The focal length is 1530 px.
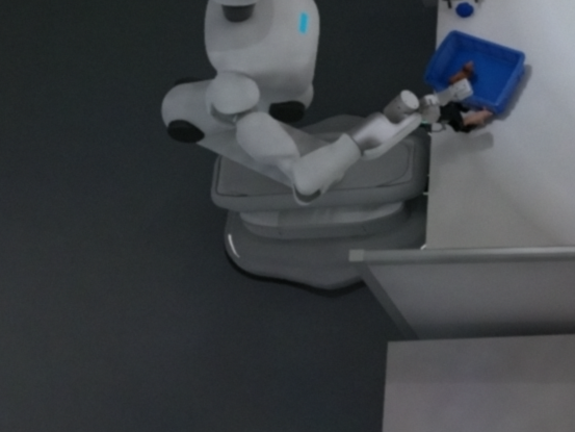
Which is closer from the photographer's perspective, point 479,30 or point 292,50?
point 292,50

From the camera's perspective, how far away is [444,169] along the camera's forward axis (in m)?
4.173

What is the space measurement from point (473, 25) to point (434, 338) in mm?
905

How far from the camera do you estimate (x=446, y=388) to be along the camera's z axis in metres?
3.902

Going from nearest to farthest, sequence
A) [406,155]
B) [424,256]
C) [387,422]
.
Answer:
[424,256], [387,422], [406,155]

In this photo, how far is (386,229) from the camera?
4.861 meters

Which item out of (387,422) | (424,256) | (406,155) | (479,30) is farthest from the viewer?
(406,155)

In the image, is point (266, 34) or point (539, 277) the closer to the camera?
point (539, 277)

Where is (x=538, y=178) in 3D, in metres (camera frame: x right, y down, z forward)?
(0.670, -0.100, 4.064)

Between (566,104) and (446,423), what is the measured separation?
0.938 m

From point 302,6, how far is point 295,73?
7.19 inches

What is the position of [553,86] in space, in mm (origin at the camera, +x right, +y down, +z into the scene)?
(731, -354, 4166)

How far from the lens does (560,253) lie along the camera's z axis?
355.1 cm

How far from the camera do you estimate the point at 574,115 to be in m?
4.108

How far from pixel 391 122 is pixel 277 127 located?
1.006 feet

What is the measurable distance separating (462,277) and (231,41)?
873 millimetres

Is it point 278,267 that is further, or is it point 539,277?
point 278,267

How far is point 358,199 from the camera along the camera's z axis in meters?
4.779

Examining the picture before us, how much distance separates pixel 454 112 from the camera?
4.103 metres

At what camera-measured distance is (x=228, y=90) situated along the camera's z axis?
12.874 feet

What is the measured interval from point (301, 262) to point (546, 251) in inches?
58.90

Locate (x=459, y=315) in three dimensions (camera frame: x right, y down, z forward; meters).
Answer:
(0.448, 0.261, 3.983)

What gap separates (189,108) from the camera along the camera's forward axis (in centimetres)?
447.9
